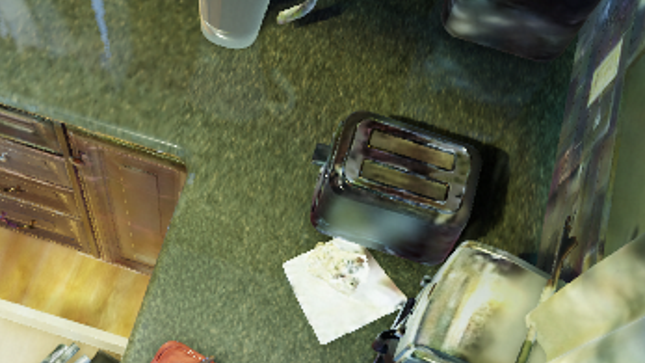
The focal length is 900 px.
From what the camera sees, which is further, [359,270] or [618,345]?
[359,270]

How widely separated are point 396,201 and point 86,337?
0.60 m

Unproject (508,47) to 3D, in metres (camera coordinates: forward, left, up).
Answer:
(1.731, -0.353, 0.254)

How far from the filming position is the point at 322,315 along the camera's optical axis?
1512 millimetres

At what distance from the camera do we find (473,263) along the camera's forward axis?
47.68 inches

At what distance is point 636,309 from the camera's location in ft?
3.14

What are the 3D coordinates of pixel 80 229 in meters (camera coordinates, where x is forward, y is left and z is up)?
(2.170, 0.589, -0.118)

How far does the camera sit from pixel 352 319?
151.7 centimetres

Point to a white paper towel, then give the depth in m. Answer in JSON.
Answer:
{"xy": [348, 268], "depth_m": 1.512}

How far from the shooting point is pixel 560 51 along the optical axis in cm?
171.8

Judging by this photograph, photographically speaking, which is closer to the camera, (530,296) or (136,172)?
(530,296)

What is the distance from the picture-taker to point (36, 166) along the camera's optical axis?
1.89 metres

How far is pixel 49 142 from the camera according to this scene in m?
1.74

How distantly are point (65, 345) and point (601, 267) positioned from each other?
991mm

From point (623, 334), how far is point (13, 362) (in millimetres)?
1101

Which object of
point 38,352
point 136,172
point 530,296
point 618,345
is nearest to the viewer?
point 618,345

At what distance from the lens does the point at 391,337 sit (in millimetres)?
1337

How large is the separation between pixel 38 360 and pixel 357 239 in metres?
0.61
